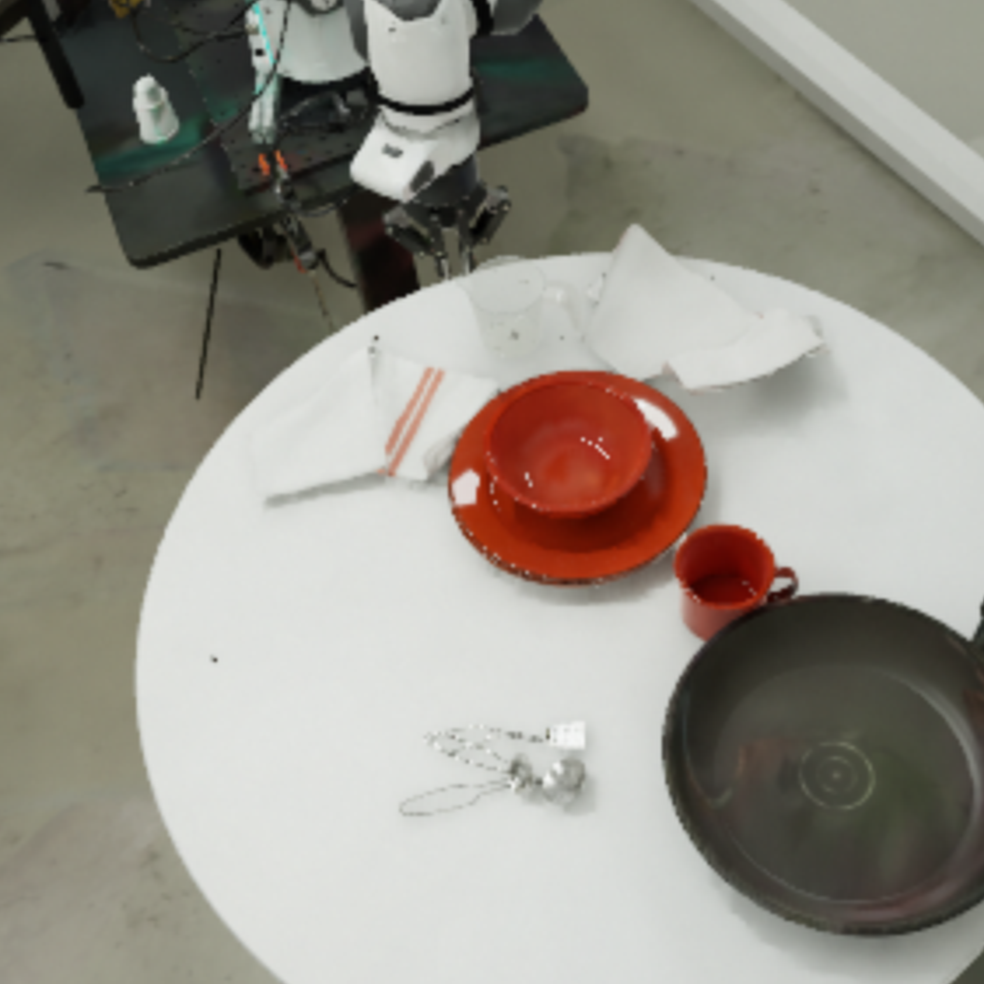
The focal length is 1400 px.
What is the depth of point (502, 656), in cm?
134.2
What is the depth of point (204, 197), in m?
1.676
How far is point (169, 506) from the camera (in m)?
2.386
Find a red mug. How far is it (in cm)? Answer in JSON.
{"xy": [726, 569], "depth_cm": 135.8}
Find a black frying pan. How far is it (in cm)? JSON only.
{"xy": [828, 698], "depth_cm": 128.3}
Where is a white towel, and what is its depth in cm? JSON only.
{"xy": [716, 344], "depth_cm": 148.4}
